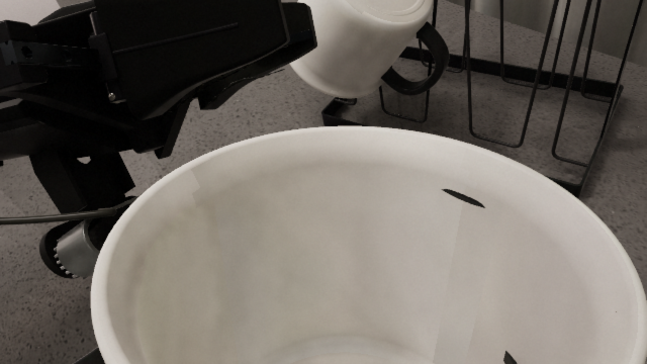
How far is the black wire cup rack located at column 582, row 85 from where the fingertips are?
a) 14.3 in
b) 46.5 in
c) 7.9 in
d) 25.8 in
a) 14.3 in
